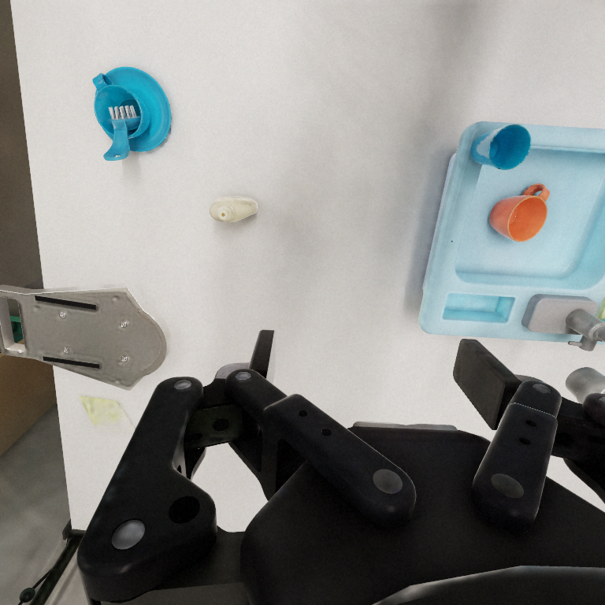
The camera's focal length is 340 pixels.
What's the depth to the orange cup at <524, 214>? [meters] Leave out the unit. 0.465
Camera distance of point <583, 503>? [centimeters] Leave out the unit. 7.5
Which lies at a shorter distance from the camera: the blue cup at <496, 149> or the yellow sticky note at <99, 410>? blue cup
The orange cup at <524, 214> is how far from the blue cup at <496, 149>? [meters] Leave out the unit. 0.130
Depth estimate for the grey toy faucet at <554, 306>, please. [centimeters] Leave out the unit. 44.4
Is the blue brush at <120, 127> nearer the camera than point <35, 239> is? yes
